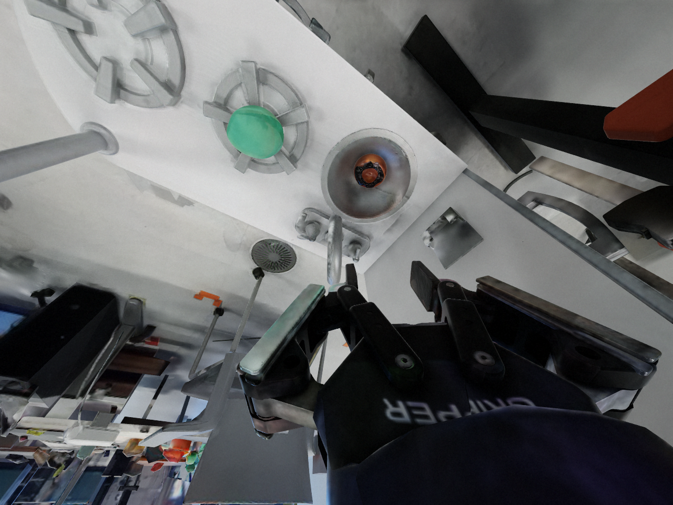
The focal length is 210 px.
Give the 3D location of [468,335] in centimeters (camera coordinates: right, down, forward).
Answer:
(4.8, 3.0, 7.7)

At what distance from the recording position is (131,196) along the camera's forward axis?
83.7 cm

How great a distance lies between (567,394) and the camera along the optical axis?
62 mm

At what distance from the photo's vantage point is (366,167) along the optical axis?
0.370 metres

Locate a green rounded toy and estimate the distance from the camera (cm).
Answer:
[246,130], 24.9 cm

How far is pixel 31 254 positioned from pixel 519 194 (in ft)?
7.327

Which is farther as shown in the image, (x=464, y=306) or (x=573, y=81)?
(x=573, y=81)

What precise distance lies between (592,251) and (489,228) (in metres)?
0.100

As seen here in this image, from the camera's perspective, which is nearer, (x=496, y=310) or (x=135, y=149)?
(x=496, y=310)

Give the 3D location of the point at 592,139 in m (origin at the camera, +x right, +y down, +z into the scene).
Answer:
(0.406, -0.179, 0.334)

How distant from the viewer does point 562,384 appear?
0.065 m

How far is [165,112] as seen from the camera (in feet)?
0.971

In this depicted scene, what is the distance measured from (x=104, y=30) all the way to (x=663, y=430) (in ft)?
1.952

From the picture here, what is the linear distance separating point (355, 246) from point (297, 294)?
899 millimetres

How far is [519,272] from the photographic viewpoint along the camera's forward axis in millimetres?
226

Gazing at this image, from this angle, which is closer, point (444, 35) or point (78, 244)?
point (444, 35)

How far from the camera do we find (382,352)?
73 mm

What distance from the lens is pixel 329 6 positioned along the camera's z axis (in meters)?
0.530
